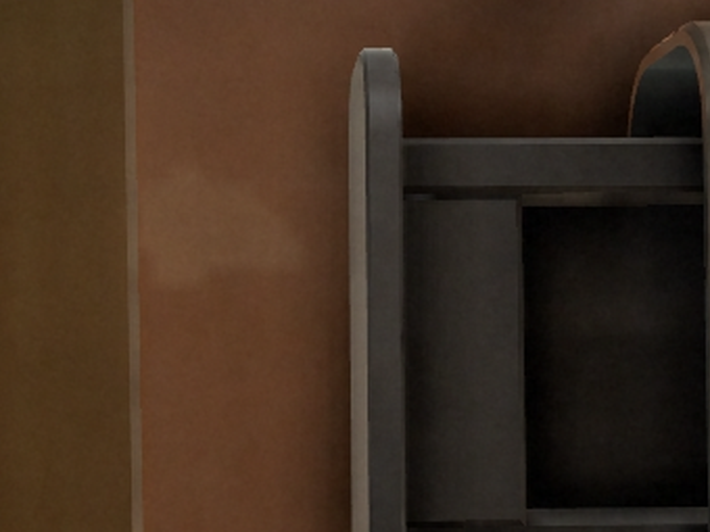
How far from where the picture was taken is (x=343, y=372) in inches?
5.52

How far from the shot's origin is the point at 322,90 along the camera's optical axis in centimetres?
14.1

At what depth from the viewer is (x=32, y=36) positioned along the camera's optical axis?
0.141 metres

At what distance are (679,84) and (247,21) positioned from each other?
0.036 m

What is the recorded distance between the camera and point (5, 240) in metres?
0.141

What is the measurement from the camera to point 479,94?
142mm

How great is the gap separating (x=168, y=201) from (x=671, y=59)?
0.138 ft

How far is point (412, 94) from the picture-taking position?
0.141 metres

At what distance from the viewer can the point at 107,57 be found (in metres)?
0.142

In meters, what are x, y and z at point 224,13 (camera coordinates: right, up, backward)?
(-0.011, 0.021, -0.141)

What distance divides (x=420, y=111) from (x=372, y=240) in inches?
1.15

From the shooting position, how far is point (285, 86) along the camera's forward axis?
14.1 centimetres

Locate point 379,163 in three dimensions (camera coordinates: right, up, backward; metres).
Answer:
(0.002, 0.007, -0.115)

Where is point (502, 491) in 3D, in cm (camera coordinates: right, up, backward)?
(1.1, -1.6, -12.2)

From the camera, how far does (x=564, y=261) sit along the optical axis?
136mm
